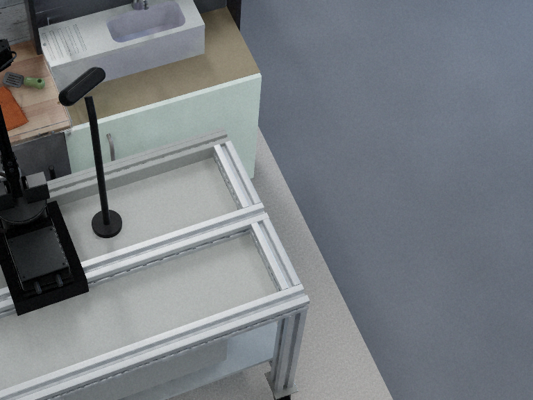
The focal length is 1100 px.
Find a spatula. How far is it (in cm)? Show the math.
Pixel: (30, 80)
Endpoints: (3, 77), (44, 86)
Size in the image = sqrt((44 - 3)^2 + (86 - 77)^2) = 42 px
Actual size: about 8.9 cm
Distance = focal length * actual size / size in the image = 1100 * 8.9 / 42 = 233.1 cm
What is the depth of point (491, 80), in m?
3.025
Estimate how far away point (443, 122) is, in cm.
293.9
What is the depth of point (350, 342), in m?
2.582
